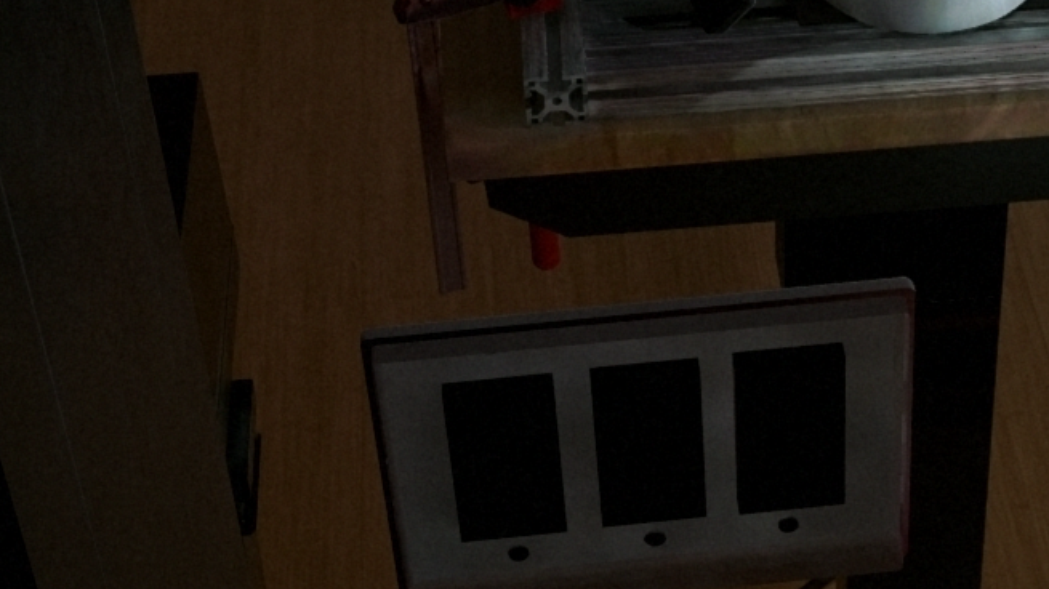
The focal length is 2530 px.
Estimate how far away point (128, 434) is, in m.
1.063
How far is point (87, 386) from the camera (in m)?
0.981
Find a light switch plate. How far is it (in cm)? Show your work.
Position in the image: (732, 471)
Edge pixels: (381, 475), (911, 424)
Apparent span = √((911 - 381)² + (475 - 424)²) = 532 px
True span ≈ 17.2 cm
Depth = focal length · true span / apparent span = 2530 · 17.2 / 532 = 81.8 cm
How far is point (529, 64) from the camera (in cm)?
152.7
